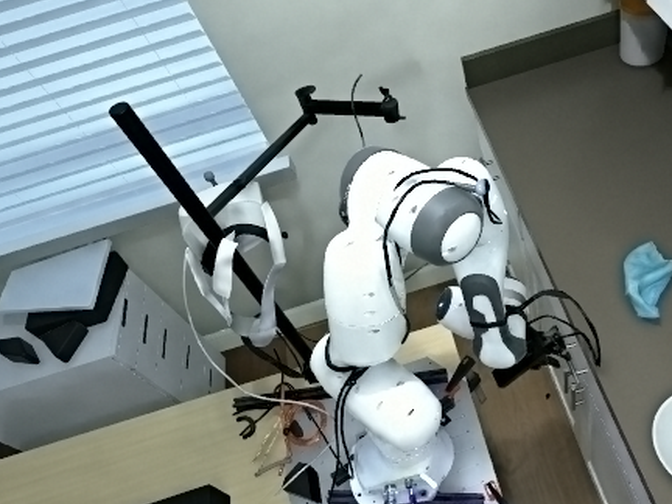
How far does the headset @ [255, 212] lie from the point of view of this shot? (in cm) Just the number. -> 111.7
Pixel [355, 294] vs the blue towel @ [641, 268]: is the first one nearer the camera? -> yes
Which has the lower depth value, pixel [525, 489] or pixel [134, 120]? -> pixel [134, 120]
Depth to pixel [59, 299], please. (in cm) Just the number. -> 199.2
